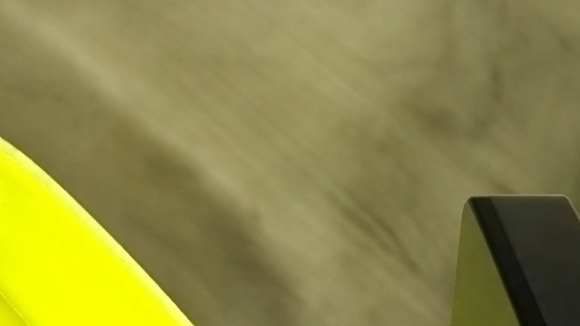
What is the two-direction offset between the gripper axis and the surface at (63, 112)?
left 3.0 cm, then down 7.2 cm

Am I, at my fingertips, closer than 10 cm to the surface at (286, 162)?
no

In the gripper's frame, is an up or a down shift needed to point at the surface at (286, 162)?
down

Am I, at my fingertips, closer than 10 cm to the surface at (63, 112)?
no

